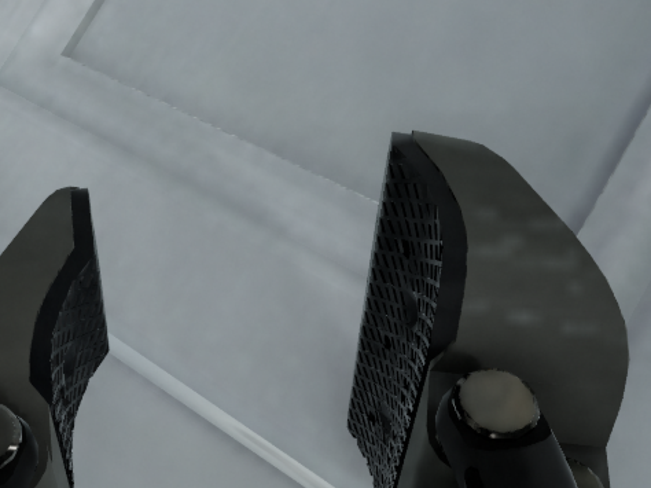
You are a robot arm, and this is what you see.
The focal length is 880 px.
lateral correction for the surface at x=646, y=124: right
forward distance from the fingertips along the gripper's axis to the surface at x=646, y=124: 2.2 cm
